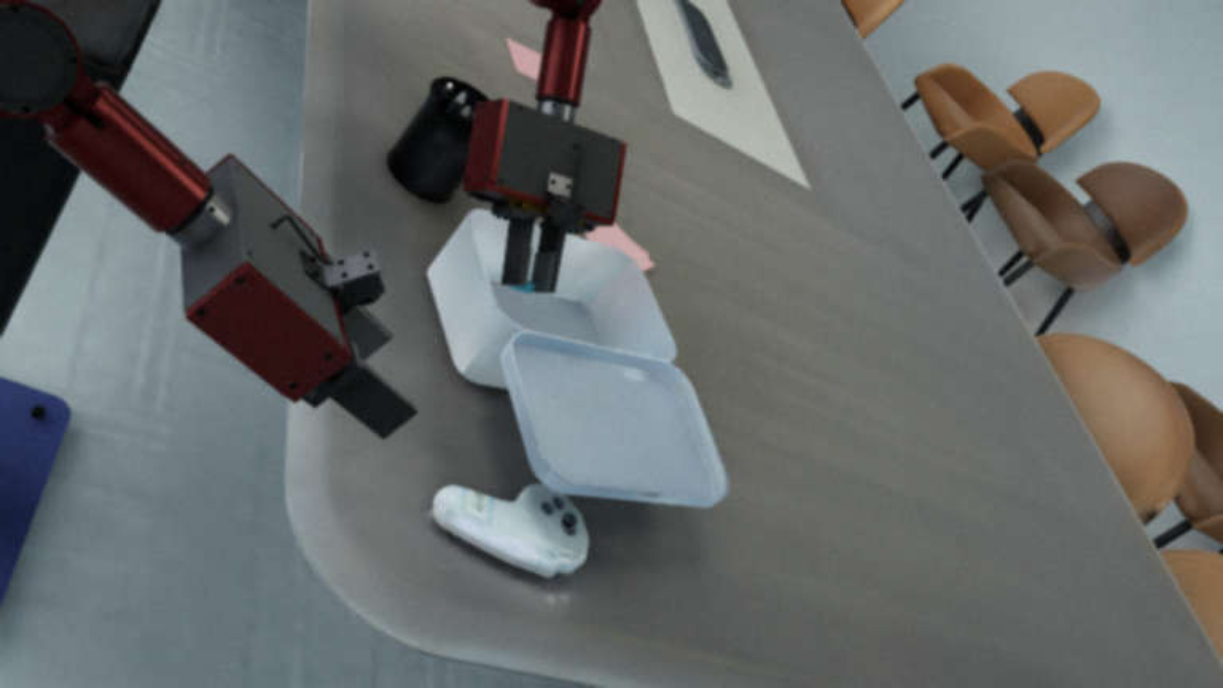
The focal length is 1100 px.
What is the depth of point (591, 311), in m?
1.189
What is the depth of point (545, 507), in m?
0.901
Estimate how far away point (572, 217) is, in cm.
99.5
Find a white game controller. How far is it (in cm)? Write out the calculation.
Position in the image: (543, 526)
Opposite edges: (439, 491), (587, 546)
Span in pixels = √((587 − 439)² + (546 − 491)²) = 158 px
Physical span ≈ 13.2 cm
Depth = focal length × physical span ÷ span in pixels = 1100 × 13.2 ÷ 158 = 91.9 cm
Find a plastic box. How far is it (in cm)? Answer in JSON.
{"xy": [572, 390], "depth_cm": 97.2}
